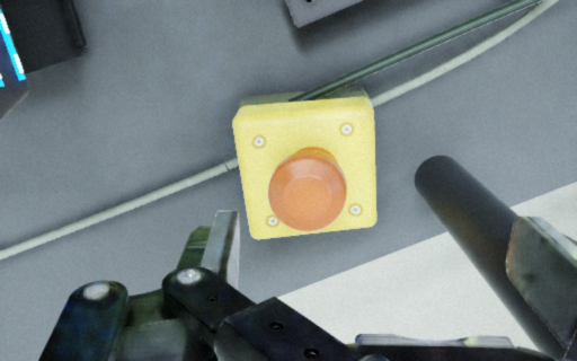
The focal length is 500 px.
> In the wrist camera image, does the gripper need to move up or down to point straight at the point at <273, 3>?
Up
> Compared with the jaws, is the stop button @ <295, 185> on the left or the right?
Left
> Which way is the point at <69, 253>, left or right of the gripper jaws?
Left
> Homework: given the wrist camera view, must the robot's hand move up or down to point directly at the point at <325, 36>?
Up
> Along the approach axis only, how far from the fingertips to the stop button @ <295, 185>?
Approximately 0.059 meters
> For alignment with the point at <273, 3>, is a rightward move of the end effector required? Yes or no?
No
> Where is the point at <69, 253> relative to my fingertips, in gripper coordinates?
Left: 0.174 meters, then down: 0.091 meters, then forward: 0.145 meters
